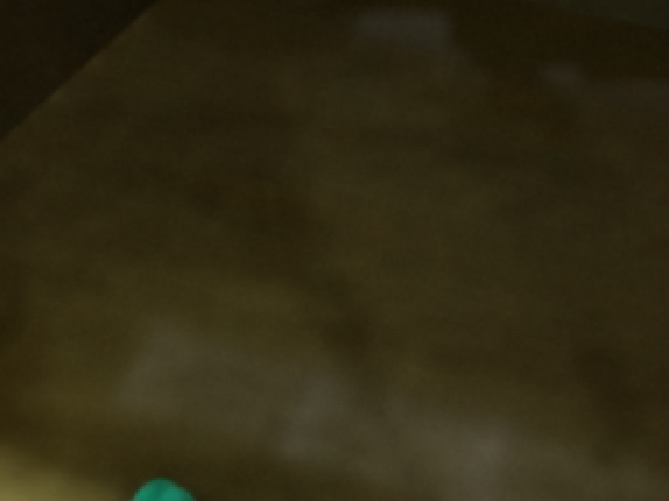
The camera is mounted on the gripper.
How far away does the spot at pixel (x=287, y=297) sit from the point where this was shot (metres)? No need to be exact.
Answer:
0.24 metres
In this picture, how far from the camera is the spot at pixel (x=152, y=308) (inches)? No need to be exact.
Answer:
9 inches
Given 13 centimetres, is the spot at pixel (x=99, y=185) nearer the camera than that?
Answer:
Nope
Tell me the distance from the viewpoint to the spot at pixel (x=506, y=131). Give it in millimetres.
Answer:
316 millimetres
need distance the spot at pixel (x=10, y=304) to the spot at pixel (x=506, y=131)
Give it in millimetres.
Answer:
166 millimetres
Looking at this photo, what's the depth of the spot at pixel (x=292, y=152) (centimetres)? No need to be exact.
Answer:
29 centimetres
